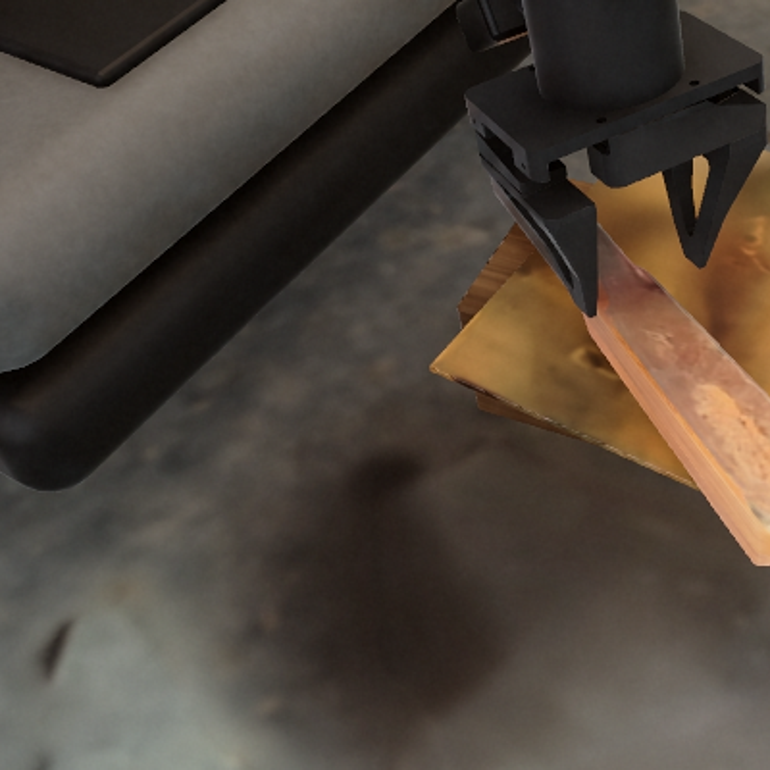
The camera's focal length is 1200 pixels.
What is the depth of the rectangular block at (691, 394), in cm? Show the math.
True size ≈ 4.7 cm
Edge pixels: (652, 423), (736, 362)
Size in the image = sqrt((736 - 652)^2 + (423 - 362)^2) = 104 px
Distance from the camera = focal length * true size / size in the image = 1200 * 4.7 / 104 = 54.2 cm
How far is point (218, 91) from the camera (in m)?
0.602
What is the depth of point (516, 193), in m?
0.464
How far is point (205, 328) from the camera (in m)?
0.636
